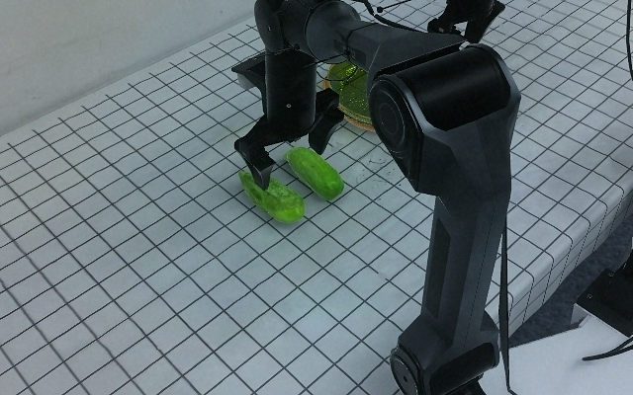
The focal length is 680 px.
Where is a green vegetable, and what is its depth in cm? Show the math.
Position in the image: (299, 161)
Opposite edges: (304, 182), (325, 160)
Apparent size = sqrt((325 - 304)^2 + (182 - 160)^2) = 30 px
True size: about 4.6 cm
Distance from the camera = focal length * true size / apparent size = 680 * 4.6 / 30 = 104.3 cm
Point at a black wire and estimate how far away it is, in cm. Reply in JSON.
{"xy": [619, 348], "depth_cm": 81.5}
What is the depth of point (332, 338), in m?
0.85
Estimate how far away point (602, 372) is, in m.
0.81
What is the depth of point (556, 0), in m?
1.42
